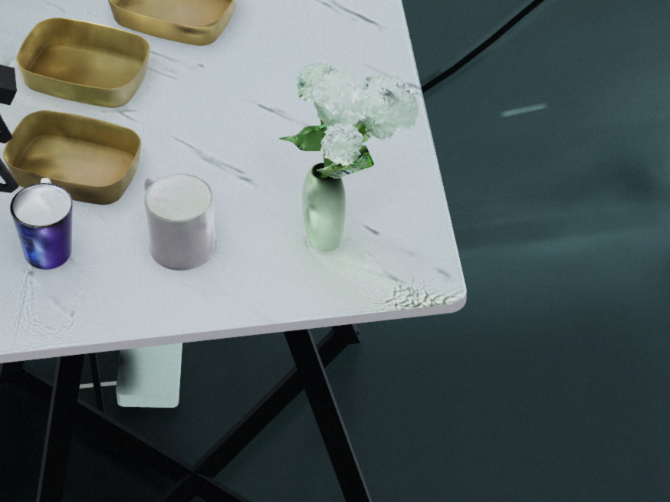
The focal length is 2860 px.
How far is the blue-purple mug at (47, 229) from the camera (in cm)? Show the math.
Actual size ≈ 10.9 cm
Edges: (34, 184), (59, 266)
Size in pixels = √((59 − 34)² + (266 − 184)²) = 86 px
Depth = focal length × actual size ÷ size in pixels = 2860 × 10.9 ÷ 86 = 362.5 cm
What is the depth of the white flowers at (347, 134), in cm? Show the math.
Actual size ≈ 12.2 cm
Edges: (339, 177), (358, 77)
Size in pixels = √((358 − 339)² + (177 − 77)²) = 102 px
Depth = focal length × actual size ÷ size in pixels = 2860 × 12.2 ÷ 102 = 342.1 cm
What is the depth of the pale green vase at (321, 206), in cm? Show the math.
Actual size ≈ 5.5 cm
Edges: (302, 206), (346, 206)
Size in pixels = 346 − 302 = 44 px
Depth = focal length × actual size ÷ size in pixels = 2860 × 5.5 ÷ 44 = 357.5 cm
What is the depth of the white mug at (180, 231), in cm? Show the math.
Actual size ≈ 12.2 cm
Edges: (176, 173), (183, 270)
Size in pixels = √((183 − 176)² + (270 − 173)²) = 97 px
Depth = focal length × actual size ÷ size in pixels = 2860 × 12.2 ÷ 97 = 359.7 cm
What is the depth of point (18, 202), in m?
3.595
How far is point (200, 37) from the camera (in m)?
3.878
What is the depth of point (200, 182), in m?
3.589
